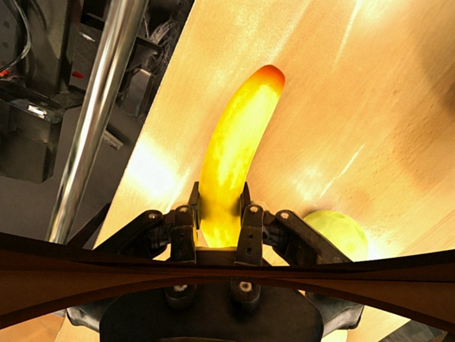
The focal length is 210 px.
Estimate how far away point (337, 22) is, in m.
0.159
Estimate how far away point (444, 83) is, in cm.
17.8
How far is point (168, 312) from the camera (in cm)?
8.0
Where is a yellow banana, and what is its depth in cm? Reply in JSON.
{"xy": [261, 91], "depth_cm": 12.6}
